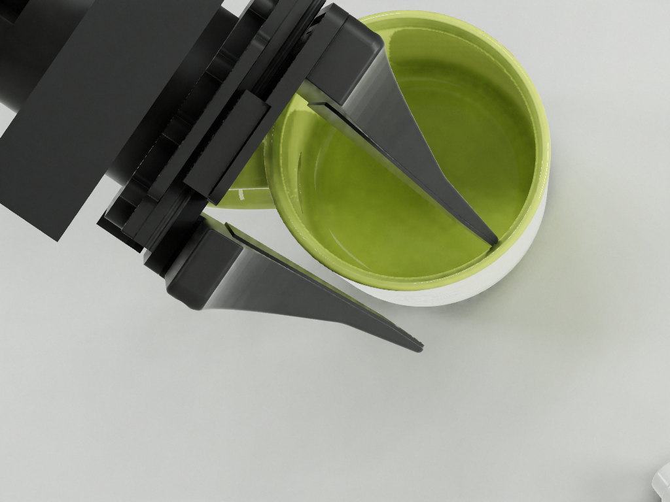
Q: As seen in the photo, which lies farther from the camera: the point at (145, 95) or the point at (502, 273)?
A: Looks like the point at (502, 273).
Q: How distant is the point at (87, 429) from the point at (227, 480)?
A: Roughly 6.7 cm in a straight line.
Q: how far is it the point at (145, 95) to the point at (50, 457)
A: Somewhere around 33.1 cm.
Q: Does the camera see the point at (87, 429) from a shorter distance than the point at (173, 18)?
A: No.
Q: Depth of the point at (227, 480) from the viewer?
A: Maybe 82.5 cm.
